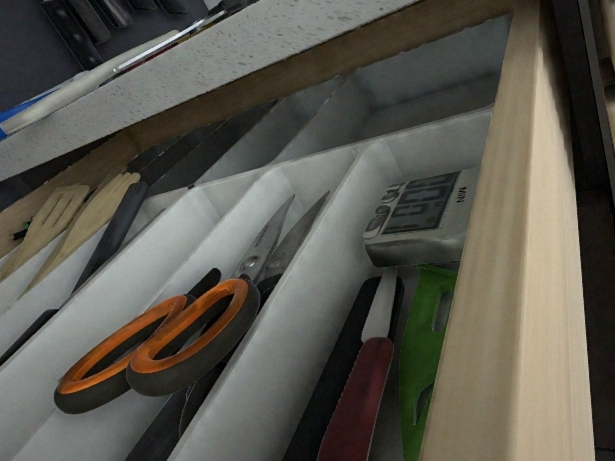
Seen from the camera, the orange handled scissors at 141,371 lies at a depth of 16 centimeters.
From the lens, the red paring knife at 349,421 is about 17 centimeters away.
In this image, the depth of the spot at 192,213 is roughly 41 centimeters.
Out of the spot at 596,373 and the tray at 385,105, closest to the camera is the spot at 596,373.
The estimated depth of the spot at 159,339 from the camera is 19 centimeters.
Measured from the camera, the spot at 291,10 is 28 centimeters away.
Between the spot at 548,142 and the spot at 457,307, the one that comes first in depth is the spot at 457,307.
